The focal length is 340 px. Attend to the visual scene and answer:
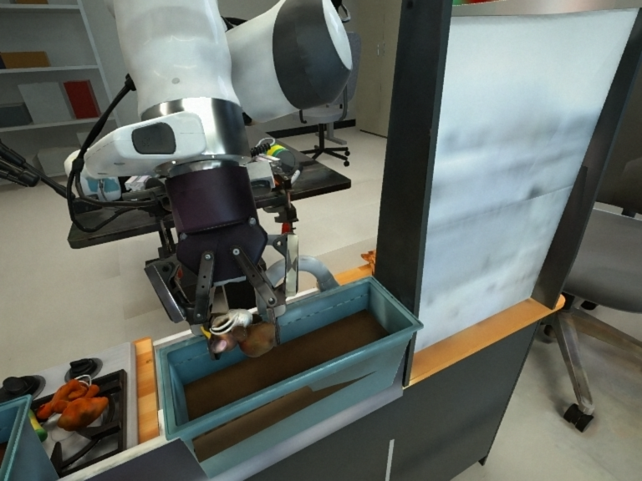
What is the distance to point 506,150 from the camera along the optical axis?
42.0cm

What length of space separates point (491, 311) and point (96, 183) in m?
0.837

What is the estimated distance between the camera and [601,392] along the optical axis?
109.5 centimetres

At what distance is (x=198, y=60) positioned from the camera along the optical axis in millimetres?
270

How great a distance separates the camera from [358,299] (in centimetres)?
43.9

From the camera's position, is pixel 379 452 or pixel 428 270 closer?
pixel 428 270

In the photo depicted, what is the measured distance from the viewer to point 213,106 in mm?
274

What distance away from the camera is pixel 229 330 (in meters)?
0.307

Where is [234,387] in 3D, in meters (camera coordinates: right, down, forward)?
(-0.091, 0.155, 0.355)

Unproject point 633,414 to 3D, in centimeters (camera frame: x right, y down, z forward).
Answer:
(95.2, 53.1, 102.6)

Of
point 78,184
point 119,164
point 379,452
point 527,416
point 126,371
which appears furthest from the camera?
point 527,416

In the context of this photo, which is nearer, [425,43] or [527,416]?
[425,43]

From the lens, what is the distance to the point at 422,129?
33.0 centimetres

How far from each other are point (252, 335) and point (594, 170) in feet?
1.780

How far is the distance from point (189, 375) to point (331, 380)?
0.155m

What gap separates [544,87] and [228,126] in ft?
1.222

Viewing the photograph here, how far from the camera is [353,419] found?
47.7 centimetres
